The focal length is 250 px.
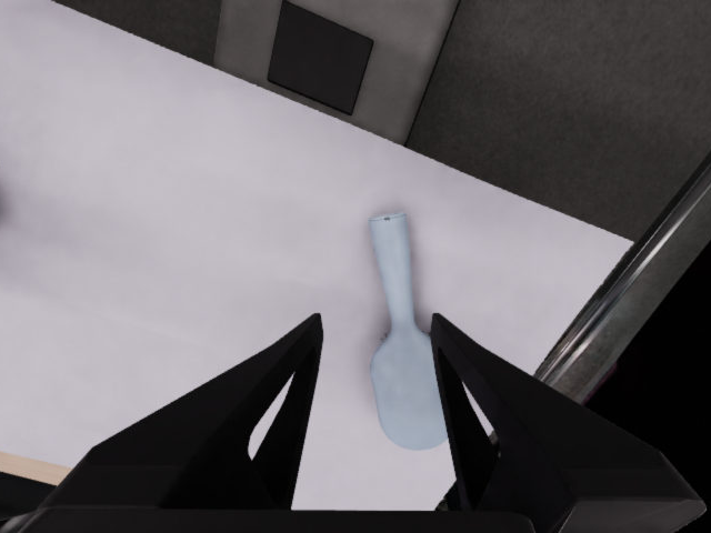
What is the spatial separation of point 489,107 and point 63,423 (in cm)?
105.6

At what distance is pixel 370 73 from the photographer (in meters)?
0.544

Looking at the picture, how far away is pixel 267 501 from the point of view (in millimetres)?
66

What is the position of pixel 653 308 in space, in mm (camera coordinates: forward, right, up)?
(807, 1107, -155)

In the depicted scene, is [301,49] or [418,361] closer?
[418,361]

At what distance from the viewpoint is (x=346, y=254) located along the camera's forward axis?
8.81 inches

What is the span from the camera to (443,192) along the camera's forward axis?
0.195 metres

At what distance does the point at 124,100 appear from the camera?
0.207 meters

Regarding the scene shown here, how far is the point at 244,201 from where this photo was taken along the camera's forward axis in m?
0.220

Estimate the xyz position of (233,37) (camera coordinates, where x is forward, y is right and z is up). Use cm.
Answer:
(55.9, -25.1, 49.0)

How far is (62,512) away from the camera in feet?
0.123

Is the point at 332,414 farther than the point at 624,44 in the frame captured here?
No

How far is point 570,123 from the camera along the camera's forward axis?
67.7 centimetres

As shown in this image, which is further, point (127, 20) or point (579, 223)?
point (127, 20)

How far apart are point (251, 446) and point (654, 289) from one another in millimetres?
1301

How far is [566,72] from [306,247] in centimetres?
93.0

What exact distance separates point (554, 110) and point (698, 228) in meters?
0.642
